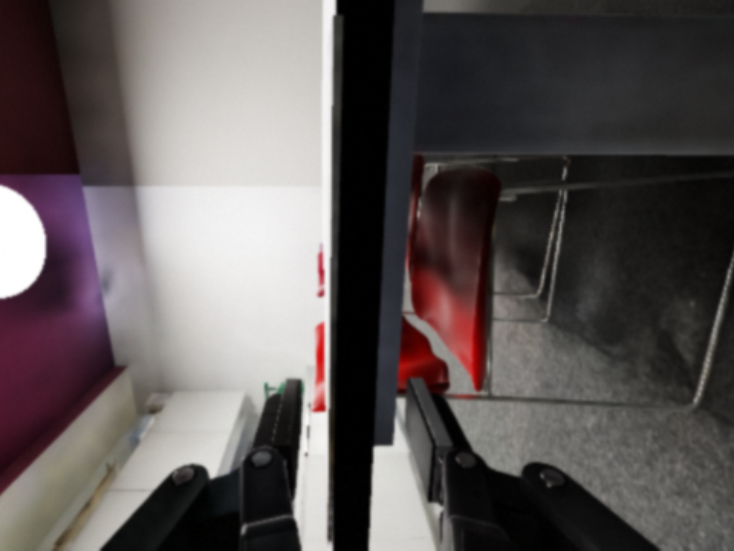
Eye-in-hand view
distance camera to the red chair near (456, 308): 88 centimetres.
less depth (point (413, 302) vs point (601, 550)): Point (601, 550).
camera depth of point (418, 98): 25 centimetres.
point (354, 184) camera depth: 18 centimetres.
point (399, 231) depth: 28 centimetres.
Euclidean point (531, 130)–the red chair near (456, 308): 64 centimetres.
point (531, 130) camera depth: 27 centimetres.
